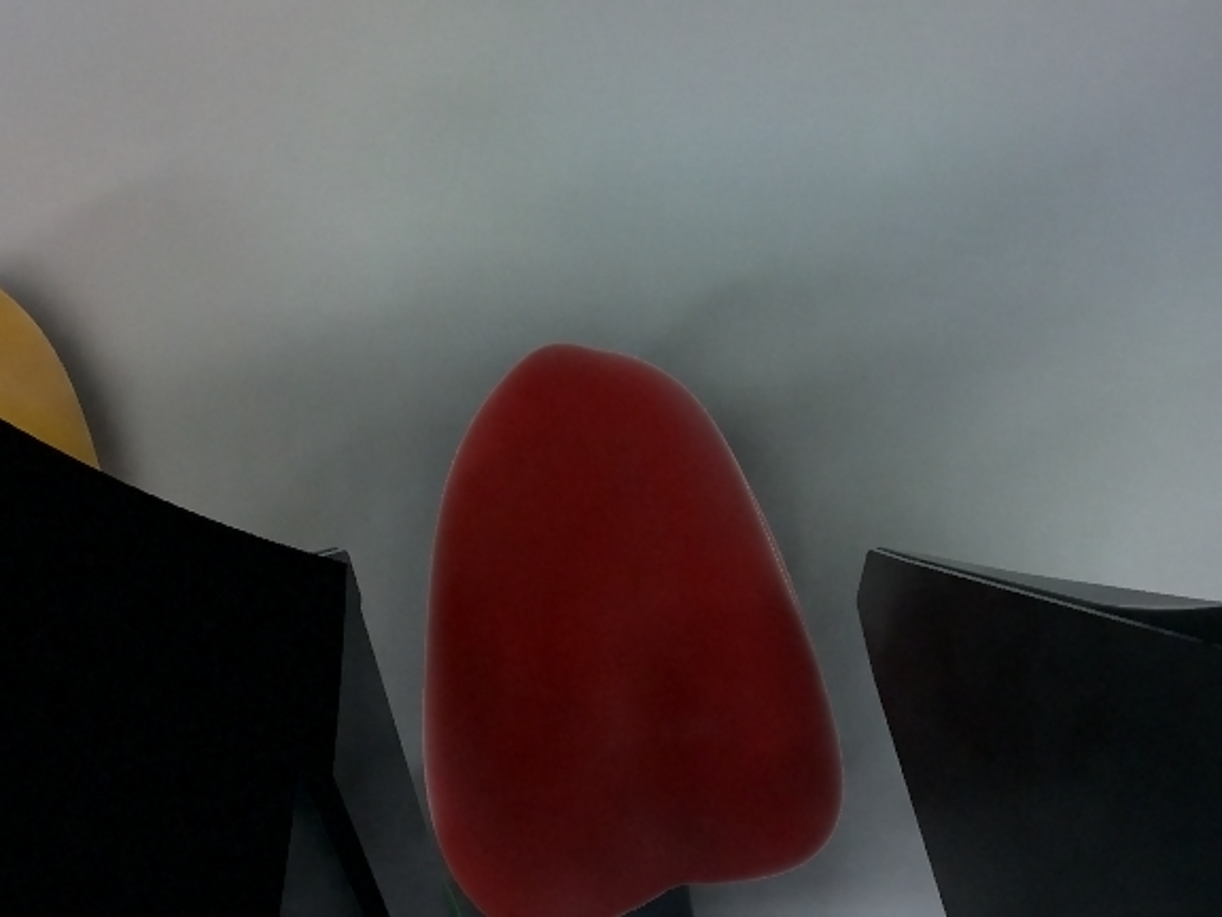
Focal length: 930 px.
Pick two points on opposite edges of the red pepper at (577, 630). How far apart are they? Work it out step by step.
Physical size ≈ 5.3 cm
Opposite edges: (426, 630), (807, 630)
Size in the image = 807 - 426 = 381 px
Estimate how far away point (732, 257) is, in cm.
17.0
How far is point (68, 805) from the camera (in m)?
0.02
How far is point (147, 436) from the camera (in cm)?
19.3
